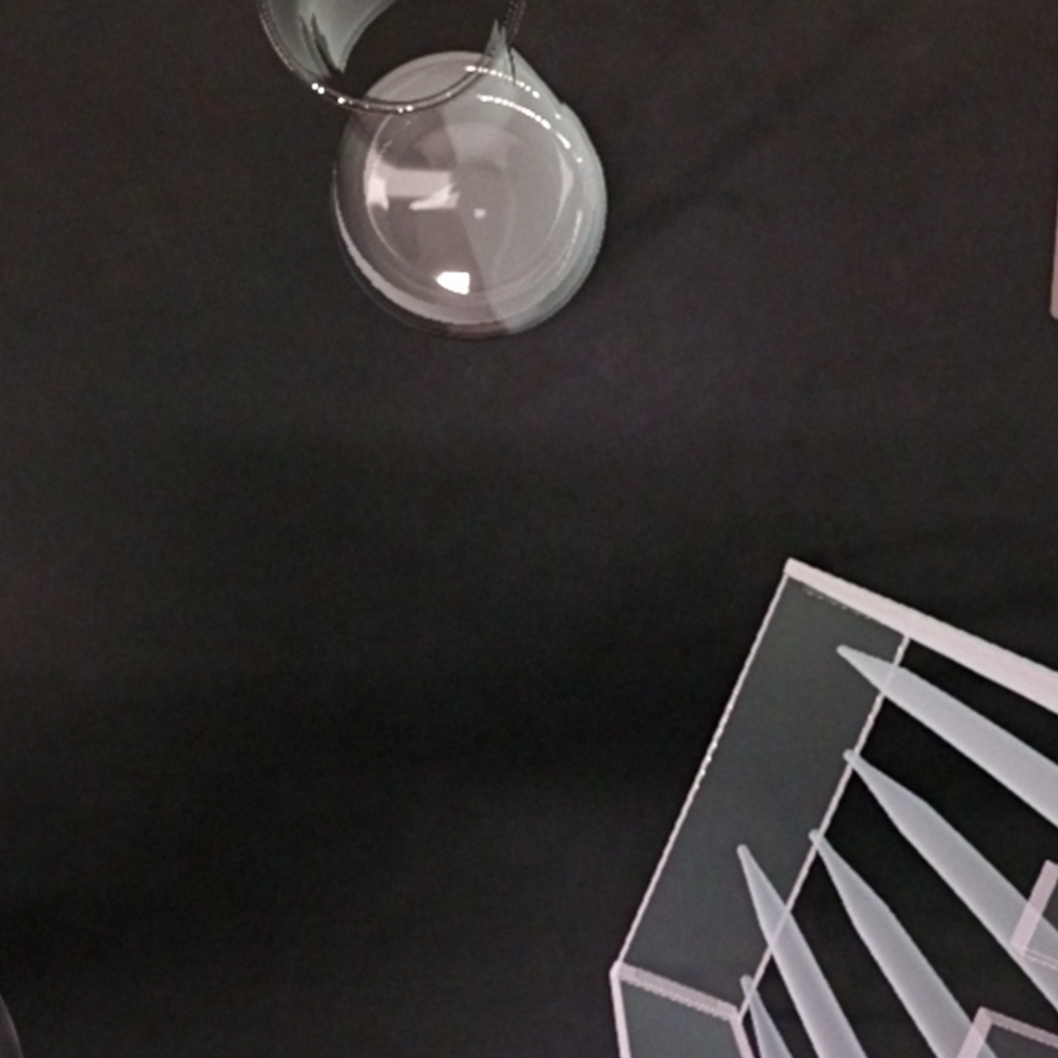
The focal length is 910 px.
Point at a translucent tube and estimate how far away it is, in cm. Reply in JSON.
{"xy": [770, 1055], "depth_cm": 21.6}
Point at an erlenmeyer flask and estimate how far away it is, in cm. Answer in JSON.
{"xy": [430, 132], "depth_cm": 17.1}
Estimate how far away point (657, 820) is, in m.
0.31
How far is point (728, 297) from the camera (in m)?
0.30
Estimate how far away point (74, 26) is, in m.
0.29
